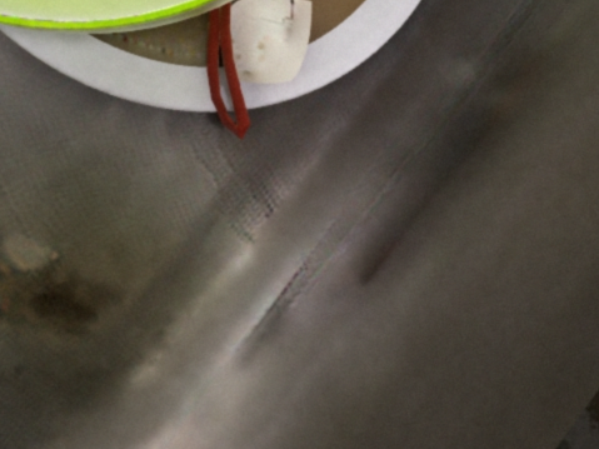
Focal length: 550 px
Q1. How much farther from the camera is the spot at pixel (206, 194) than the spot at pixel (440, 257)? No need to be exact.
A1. 0.04 m

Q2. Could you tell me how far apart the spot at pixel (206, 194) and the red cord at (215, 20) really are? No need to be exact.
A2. 0.06 m

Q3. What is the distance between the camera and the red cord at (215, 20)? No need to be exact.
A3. 0.19 m

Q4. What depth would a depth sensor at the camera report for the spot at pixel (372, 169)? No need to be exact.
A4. 0.21 m

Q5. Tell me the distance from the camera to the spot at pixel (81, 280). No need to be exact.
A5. 0.21 m

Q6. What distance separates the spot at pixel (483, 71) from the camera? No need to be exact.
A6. 0.20 m

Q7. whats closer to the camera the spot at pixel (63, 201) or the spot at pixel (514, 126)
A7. the spot at pixel (514, 126)

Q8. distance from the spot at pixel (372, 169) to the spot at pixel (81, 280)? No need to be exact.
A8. 0.11 m

